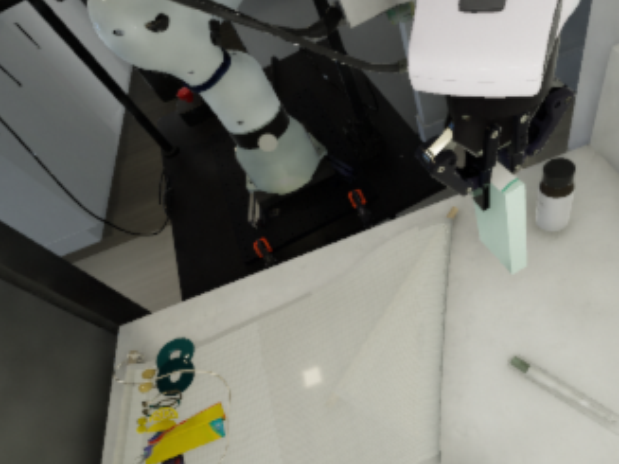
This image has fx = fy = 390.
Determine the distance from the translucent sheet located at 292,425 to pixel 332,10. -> around 432 mm
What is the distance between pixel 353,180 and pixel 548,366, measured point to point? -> around 570 mm
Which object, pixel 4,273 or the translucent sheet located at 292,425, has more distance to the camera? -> pixel 4,273
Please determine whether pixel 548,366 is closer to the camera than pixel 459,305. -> yep
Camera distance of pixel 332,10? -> around 291 mm
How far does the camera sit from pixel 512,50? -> around 165 mm
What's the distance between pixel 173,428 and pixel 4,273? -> around 309 mm
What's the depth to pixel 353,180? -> around 859 mm
